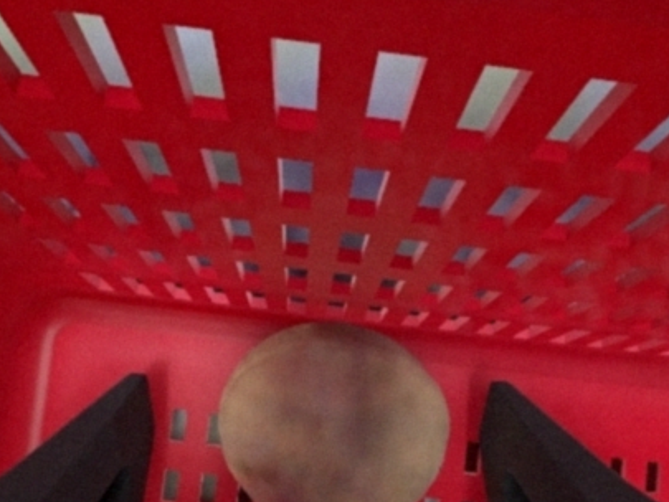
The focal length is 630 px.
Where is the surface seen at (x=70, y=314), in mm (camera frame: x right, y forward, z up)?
(-52, 124, -13)

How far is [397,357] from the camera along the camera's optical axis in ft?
0.327

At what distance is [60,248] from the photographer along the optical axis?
0.323ft

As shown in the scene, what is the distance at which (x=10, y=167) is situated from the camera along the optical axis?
6.7cm

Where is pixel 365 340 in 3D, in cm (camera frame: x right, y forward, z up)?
(0.5, 10.1, -1.4)

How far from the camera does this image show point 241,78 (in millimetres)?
47

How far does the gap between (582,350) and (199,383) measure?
76mm

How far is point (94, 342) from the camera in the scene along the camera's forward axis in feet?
0.405

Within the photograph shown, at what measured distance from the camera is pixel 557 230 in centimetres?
7.0

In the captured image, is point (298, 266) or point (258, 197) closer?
point (258, 197)

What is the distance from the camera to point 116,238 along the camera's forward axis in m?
0.086

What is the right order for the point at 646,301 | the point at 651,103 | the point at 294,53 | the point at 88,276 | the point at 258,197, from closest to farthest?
the point at 651,103
the point at 258,197
the point at 646,301
the point at 88,276
the point at 294,53

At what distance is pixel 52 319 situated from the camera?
12.3 centimetres

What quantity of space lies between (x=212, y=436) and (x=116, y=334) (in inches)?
1.13

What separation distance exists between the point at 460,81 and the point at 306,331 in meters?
0.064

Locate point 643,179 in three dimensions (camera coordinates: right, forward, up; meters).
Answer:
(0.027, 0.055, 0.006)

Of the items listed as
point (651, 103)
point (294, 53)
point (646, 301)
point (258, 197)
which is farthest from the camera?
point (294, 53)

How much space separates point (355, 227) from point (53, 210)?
38 millimetres

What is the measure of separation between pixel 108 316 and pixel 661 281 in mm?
97

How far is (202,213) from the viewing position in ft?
0.242

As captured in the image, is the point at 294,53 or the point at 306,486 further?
the point at 294,53

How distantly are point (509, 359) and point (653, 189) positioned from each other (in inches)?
2.95

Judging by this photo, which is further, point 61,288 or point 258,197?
point 61,288
